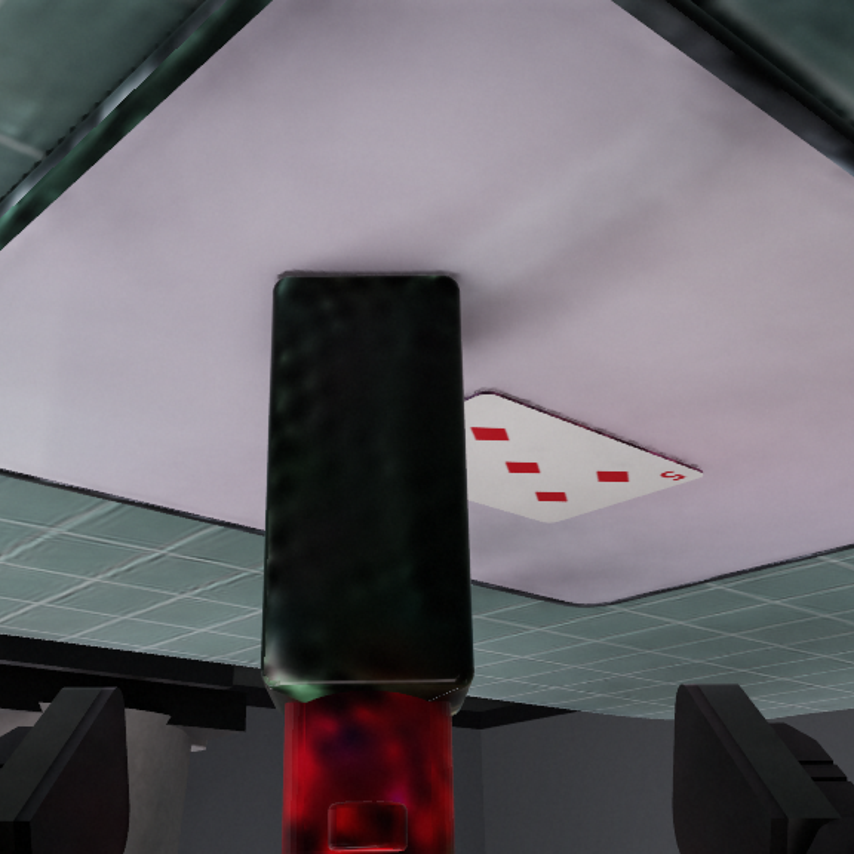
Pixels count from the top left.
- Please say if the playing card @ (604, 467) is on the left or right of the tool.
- Right
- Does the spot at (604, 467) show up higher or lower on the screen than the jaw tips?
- Higher
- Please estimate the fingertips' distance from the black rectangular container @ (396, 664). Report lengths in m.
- 0.041 m
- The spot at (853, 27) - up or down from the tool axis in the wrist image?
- Up
